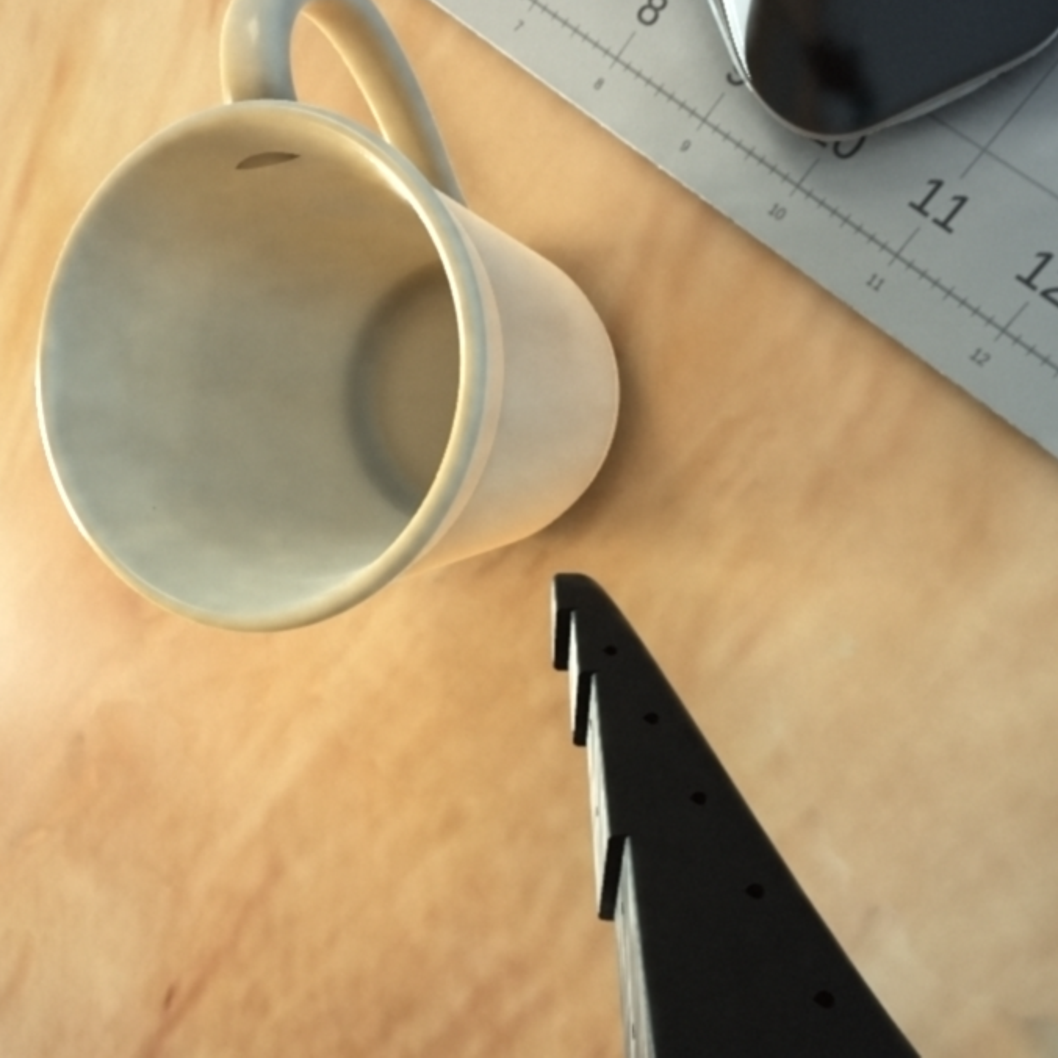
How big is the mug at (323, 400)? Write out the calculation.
True size ~ 8.0 cm
Opposite edges: (140, 145), (442, 565)
Apparent size = sqrt((442 - 140)**2 + (565 - 145)**2) = 517 px
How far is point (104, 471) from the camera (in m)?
0.164
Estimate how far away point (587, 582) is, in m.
0.120
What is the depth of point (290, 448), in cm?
21.3
